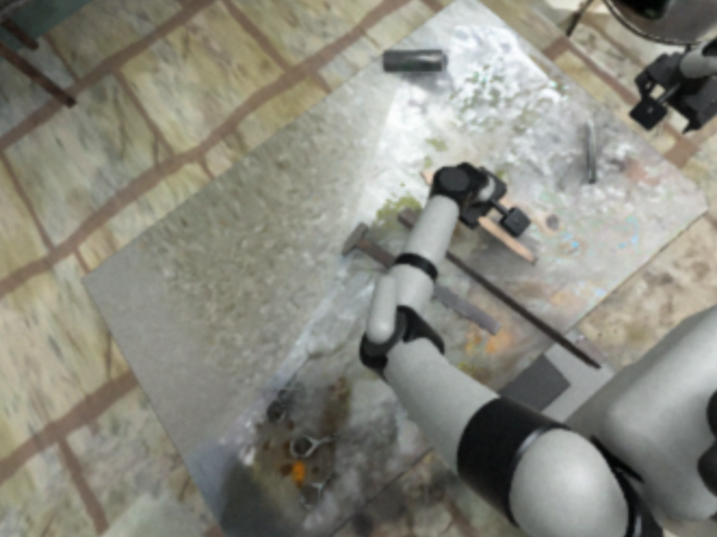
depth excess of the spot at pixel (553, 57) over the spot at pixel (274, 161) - 30.6 inches.
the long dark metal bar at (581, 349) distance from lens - 35.2 inches.
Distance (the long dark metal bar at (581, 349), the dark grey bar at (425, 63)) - 27.1 inches.
